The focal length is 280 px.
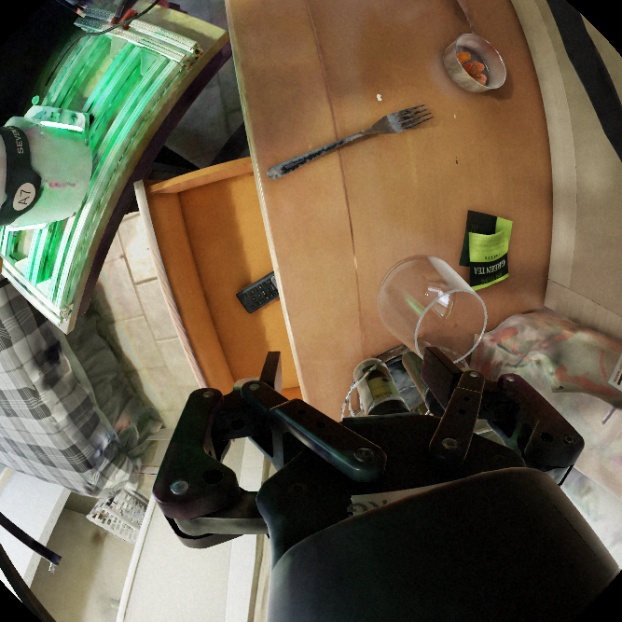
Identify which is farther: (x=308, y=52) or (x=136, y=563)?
(x=136, y=563)

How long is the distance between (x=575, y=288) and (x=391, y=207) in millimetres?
290

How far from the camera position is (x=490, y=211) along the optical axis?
0.903ft

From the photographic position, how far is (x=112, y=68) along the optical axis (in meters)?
0.21

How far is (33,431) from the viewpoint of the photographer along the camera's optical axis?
701 mm

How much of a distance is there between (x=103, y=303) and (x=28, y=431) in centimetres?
77.1

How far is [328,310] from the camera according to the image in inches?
12.30

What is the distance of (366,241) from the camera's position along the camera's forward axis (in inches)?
11.19

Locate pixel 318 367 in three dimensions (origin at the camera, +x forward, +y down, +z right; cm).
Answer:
(34.3, 7.1, 0.9)

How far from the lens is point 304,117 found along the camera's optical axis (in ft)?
0.75

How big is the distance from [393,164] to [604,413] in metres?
0.32

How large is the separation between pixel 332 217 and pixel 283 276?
0.261 ft

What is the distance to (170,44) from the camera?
221 millimetres

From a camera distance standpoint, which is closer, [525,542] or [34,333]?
[525,542]

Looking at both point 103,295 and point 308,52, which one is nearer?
point 308,52

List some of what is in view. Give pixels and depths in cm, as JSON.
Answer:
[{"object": "laundry basket", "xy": [121, 505], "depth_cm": 117.3}, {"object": "black remote", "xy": [261, 296], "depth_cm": 53.0}, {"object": "measuring cup", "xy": [482, 53], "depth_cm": 18.3}, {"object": "silver fork", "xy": [385, 124], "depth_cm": 23.3}, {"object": "clear drinking glass", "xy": [428, 312], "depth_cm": 30.3}]

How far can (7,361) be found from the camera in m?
0.57

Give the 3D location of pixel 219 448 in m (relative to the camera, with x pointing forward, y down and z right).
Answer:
(0.102, 0.057, -0.038)
